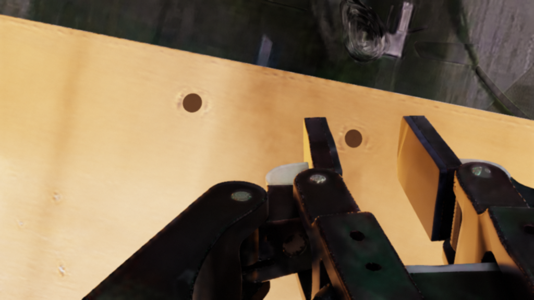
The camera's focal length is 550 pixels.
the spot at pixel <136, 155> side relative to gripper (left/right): Left.
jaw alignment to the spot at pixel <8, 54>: Left: 15.0 centimeters / up: 0.2 centimeters.
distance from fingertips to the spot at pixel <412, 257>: 12.2 centimeters.
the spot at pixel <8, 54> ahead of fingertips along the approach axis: 10.5 centimeters.
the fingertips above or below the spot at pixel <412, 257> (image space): Above.
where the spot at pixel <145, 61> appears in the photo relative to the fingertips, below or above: Above.
